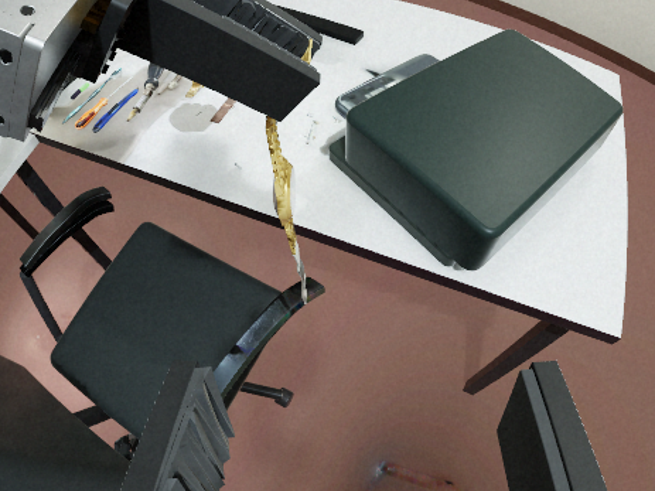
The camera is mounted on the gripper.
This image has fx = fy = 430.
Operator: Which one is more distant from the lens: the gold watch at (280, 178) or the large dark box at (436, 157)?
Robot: large dark box
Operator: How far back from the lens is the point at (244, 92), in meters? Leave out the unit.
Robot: 0.168
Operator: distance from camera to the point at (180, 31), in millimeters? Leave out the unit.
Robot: 138
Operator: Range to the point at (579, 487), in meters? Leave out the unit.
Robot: 0.062
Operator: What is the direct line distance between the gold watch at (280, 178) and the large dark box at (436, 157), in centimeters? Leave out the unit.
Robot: 33.8
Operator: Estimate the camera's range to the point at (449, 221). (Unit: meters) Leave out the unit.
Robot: 0.516
